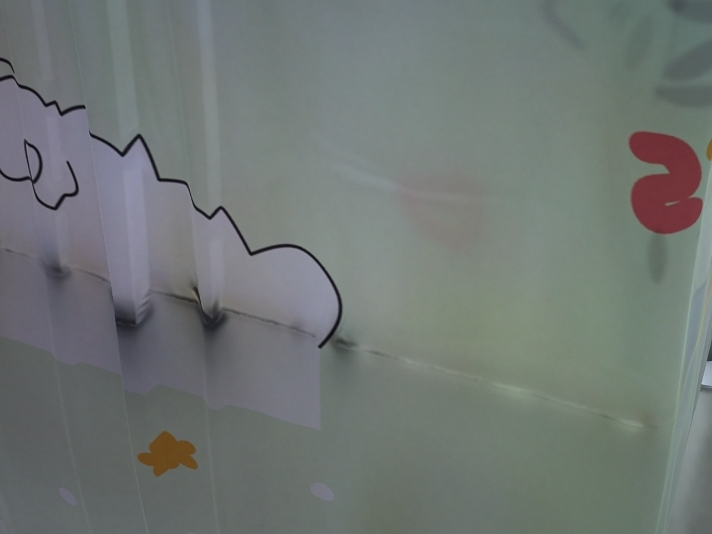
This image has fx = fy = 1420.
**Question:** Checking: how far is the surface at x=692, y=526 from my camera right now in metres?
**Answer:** 2.15 m.

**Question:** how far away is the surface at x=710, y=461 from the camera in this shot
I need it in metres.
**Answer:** The camera is 2.25 m from the surface at x=710, y=461.

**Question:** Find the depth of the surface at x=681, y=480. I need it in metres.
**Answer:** Close to 2.22 m.

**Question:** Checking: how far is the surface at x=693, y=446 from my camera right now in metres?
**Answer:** 2.27 m from the camera.

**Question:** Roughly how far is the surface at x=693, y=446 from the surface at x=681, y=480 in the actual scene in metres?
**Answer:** ~0.08 m

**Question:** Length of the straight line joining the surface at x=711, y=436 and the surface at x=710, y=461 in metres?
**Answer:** About 0.05 m apart.

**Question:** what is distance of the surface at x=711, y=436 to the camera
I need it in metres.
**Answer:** Roughly 2.29 m from the viewpoint.

